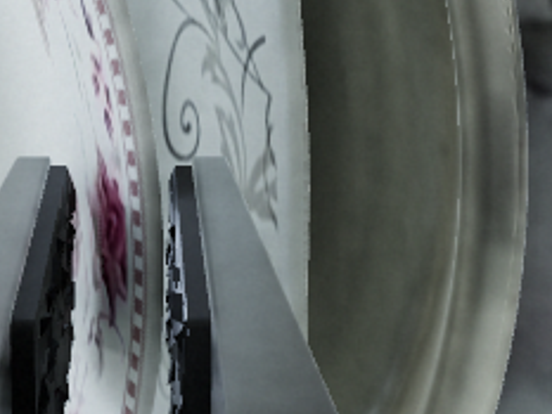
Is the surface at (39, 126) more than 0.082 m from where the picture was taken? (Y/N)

Y

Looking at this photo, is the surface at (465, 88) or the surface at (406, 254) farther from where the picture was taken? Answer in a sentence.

It's the surface at (406, 254).

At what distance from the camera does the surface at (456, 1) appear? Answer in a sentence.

It's about 0.167 m away.

